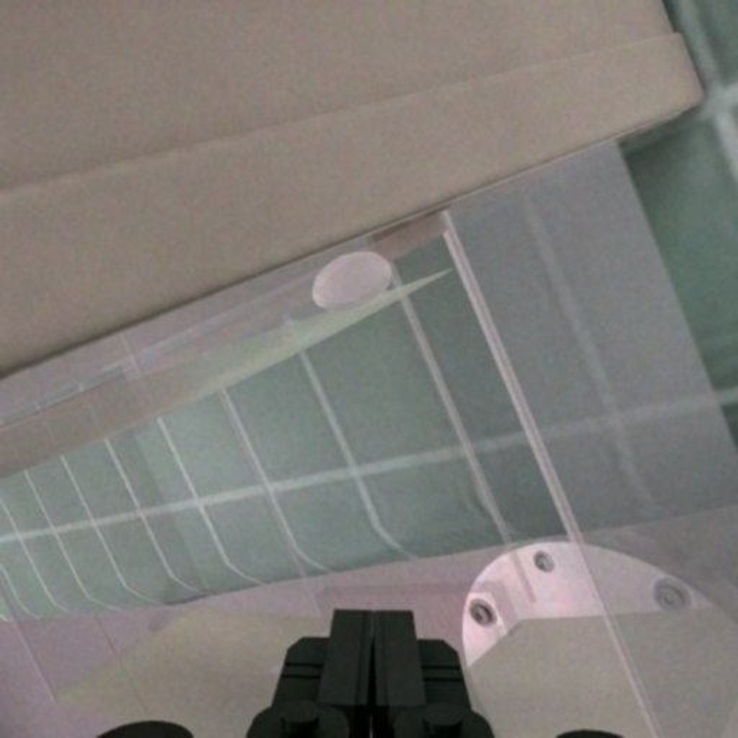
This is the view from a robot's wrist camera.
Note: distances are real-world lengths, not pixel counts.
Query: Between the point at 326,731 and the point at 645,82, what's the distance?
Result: ~9.7 cm.
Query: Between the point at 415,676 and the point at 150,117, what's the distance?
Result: ~8.8 cm.
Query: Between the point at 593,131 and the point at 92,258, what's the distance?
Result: ~7.2 cm.
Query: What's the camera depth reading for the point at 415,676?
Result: ~12.3 cm.
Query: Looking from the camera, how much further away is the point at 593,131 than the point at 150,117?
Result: ~4.3 cm.
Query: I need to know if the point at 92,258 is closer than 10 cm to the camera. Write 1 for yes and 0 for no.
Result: 1
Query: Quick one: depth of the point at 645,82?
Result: ~12.3 cm.
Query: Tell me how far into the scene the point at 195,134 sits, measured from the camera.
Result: ~7.0 cm.
